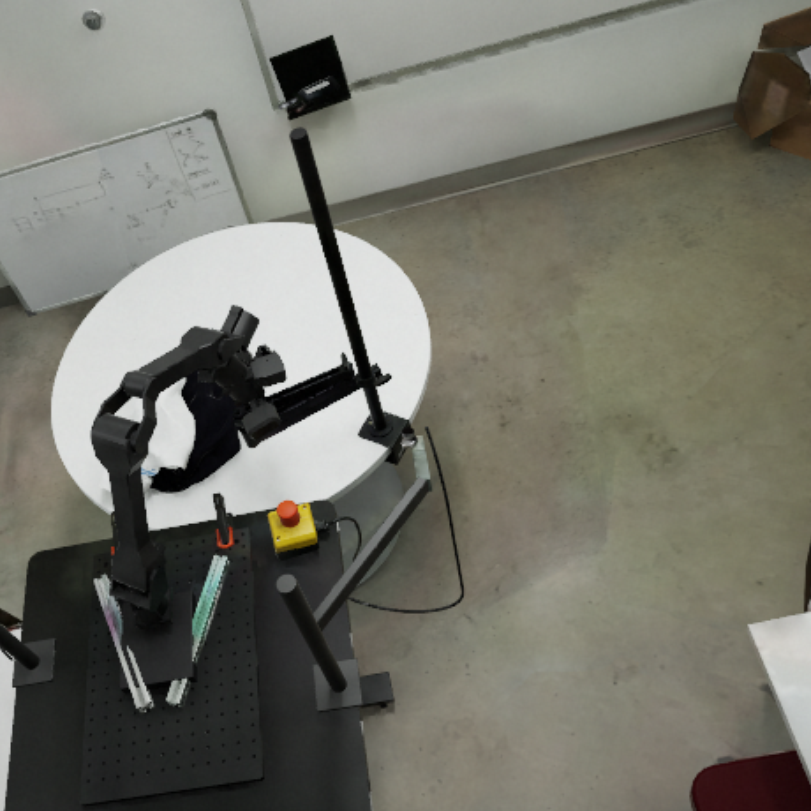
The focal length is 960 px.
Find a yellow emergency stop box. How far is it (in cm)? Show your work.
Position in the image: (300, 540)
Opposite edges: (271, 537), (327, 522)
Span in the image = sqrt((327 - 271)^2 + (537 - 522)^2) = 58 px
Actual span ≈ 10.8 cm
Depth = focal length * actual span / span in the image = 960 * 10.8 / 58 = 178.8 cm
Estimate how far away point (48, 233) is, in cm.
327.0
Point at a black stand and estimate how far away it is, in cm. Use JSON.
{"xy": [316, 205], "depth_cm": 149.6}
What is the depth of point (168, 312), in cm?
235.1
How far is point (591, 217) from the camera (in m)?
3.19
